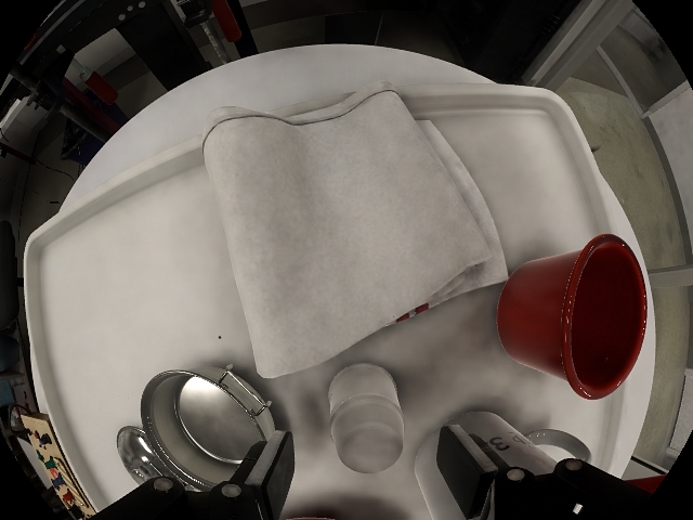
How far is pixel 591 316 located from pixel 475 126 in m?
0.18

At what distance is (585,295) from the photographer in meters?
0.14

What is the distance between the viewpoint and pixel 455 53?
105.2 cm

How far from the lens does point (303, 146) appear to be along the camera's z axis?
0.14 meters

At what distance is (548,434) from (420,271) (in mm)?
174

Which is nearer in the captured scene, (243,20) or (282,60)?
(282,60)

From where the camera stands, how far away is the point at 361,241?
0.487ft

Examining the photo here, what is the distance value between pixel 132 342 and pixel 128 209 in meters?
0.12

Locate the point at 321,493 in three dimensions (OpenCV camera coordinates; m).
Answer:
(-0.020, 0.186, 0.154)

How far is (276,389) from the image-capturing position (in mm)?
165

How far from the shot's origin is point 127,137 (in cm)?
19.7

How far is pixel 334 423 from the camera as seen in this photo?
0.11 m

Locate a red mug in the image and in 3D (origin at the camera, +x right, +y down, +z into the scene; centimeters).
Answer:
[546, 326], at (10.4, 3.5, 10.8)

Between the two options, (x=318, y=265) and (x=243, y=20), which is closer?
(x=318, y=265)

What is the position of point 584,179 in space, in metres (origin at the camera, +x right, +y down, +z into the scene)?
(0.224, -0.076, 0.172)

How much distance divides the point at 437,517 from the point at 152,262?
10.45 inches

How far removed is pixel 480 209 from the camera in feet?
0.56

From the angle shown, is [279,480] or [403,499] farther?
[403,499]

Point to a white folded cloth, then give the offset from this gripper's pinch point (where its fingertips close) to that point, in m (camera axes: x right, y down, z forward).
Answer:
[355,187], offset (-0.003, -0.119, 0.059)
